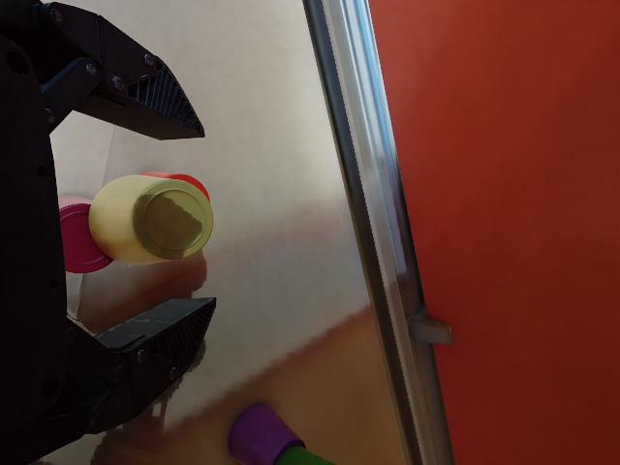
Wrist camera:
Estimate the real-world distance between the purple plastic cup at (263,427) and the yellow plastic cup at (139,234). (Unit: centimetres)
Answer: 32.0 centimetres
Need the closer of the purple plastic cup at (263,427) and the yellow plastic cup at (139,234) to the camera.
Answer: the yellow plastic cup
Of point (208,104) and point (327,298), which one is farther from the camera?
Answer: point (327,298)
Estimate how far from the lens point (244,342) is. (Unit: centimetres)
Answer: 44.4 centimetres
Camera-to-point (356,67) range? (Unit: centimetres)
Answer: 50.9 centimetres
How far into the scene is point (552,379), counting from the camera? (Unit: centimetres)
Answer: 47.8 centimetres
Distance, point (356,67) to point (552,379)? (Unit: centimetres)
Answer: 53.6 centimetres
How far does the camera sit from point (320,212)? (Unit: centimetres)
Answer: 52.9 centimetres
